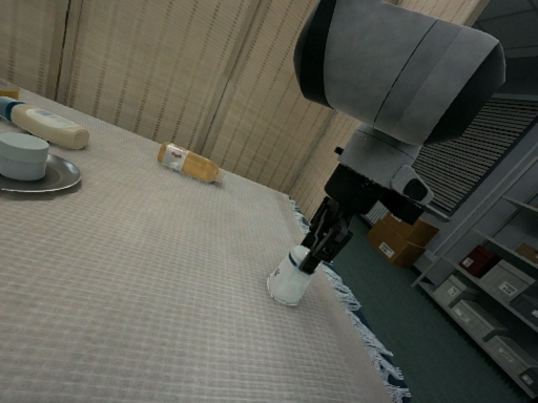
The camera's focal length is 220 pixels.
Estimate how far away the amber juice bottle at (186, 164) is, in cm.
59.3
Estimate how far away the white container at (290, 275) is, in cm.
36.7
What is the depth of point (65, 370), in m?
0.188
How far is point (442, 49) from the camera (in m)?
0.166
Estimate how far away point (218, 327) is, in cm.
28.4
